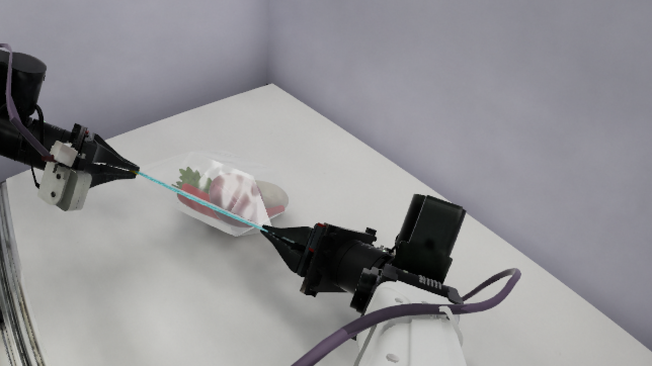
<question>From the camera, how far is the clear zip top bag (mm)? Answer in JSON.</question>
<answer>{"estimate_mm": 519}</answer>
